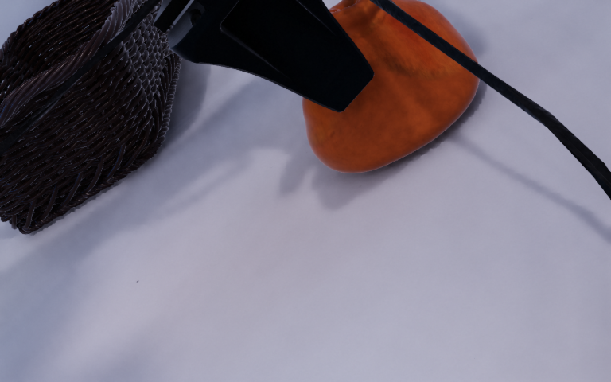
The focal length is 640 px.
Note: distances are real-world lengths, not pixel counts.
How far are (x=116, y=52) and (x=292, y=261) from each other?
8.46 inches

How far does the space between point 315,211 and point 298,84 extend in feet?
0.27

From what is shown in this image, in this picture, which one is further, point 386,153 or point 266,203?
point 266,203

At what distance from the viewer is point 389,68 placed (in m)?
0.28

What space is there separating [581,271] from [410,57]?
0.410 ft

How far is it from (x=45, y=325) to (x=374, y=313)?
0.727 feet

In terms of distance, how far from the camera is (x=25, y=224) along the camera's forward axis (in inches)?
18.90

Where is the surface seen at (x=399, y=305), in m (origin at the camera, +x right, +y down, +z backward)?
(0.034, 0.041, -0.231)

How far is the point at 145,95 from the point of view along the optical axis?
462 millimetres

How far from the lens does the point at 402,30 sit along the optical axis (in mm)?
288

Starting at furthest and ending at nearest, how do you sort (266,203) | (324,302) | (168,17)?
(266,203) > (324,302) > (168,17)

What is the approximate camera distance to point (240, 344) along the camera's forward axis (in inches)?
10.33

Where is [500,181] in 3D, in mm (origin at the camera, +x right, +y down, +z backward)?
(77, -4, -252)

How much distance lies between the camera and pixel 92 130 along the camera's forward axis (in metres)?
0.43

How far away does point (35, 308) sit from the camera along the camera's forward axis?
15.39 inches

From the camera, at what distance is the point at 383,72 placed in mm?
280

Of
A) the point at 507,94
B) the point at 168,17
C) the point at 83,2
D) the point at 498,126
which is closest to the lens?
the point at 507,94

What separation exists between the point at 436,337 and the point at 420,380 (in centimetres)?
1.7

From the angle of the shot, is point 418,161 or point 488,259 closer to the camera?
point 488,259

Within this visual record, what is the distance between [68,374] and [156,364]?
6.2cm

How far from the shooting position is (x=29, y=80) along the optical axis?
1.295 ft

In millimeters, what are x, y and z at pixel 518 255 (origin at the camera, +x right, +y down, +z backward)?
(73, 22, -219)

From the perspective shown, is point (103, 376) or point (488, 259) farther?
point (103, 376)
